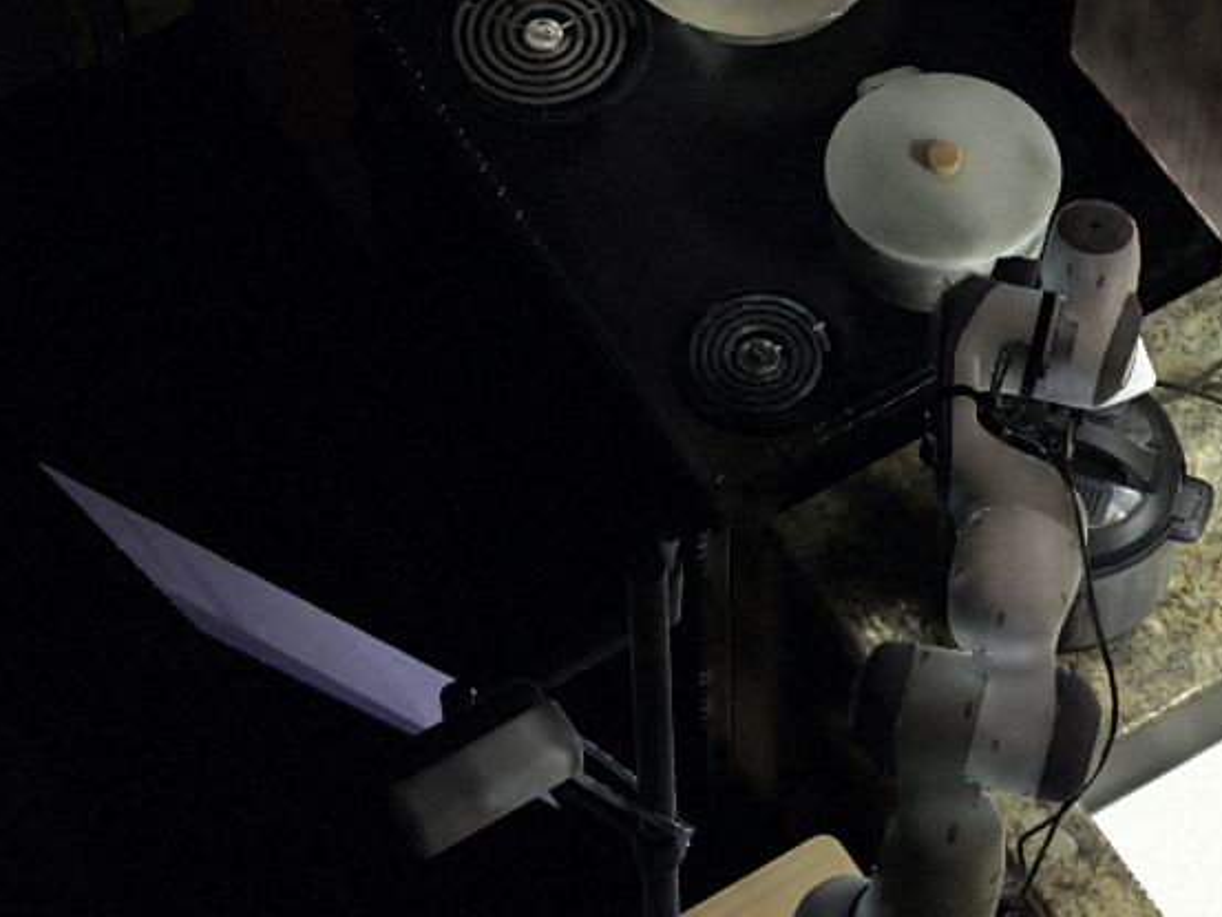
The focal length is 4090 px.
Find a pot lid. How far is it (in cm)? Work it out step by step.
Pixel: (960, 188)
Opposite edges: (824, 170), (1060, 170)
Span in the image = 1060 − 824 = 236 px
Actual span ≈ 24.3 cm
Distance from the camera = focal length × actual span ÷ span in the image = 4090 × 24.3 ÷ 236 = 421.1 cm
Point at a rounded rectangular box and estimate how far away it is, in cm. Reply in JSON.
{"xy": [502, 743], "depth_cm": 376.2}
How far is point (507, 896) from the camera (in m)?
4.943
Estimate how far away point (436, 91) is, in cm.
445.6
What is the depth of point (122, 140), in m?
5.555
